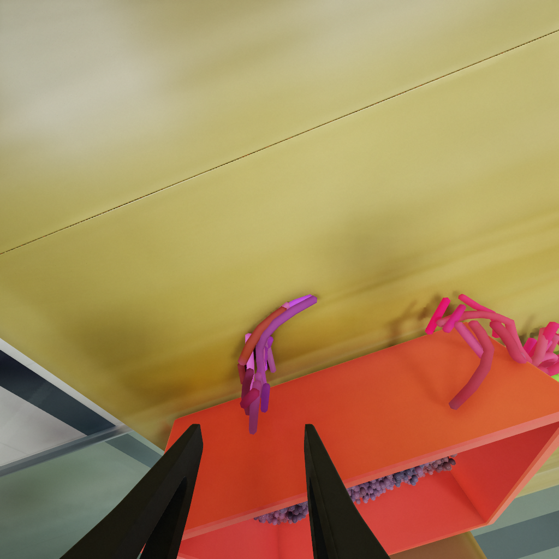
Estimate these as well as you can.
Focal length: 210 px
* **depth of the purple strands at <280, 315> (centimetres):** 11.4
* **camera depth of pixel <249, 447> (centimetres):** 12.4
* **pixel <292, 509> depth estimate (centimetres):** 18.1
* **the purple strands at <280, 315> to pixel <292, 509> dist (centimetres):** 19.3
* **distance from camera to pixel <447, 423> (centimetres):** 10.5
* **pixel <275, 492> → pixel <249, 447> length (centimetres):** 2.6
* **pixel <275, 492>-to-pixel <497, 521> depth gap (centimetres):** 50.0
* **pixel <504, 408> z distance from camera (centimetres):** 10.3
